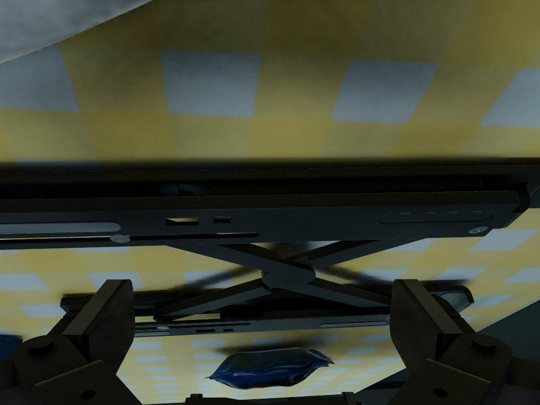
How far does the black laptop stand near x=377, y=202 lie from the point of view of this shot (inches)? A rough figure will do. Say it as you would aloud. Six inches.
How much distance separates the camera from the small blue packet near x=265, y=374 (inches)? A rough figure will do. Say it as you would aloud. Sixteen inches.
Depth to the spot at x=37, y=155, please. [inches] A rough figure will do. Say it as you would aloud. Six inches.
Give me the depth of the spot at x=507, y=237. [inches] A rough figure will do. Say it as you would aloud. Ten inches.
how about the spot at x=108, y=151, is it farther than 4 inches from the camera
Write 1 for yes and 0 for no. 1
Please tell me the depth of the spot at x=523, y=54 as seen from the camera. [inches] A rough figure will do. Say it as you would aloud. Five inches.
Looking at this photo, what's the depth of the spot at x=207, y=148 (inches)? A rough figure will do. Say it as you would aloud. Six inches.
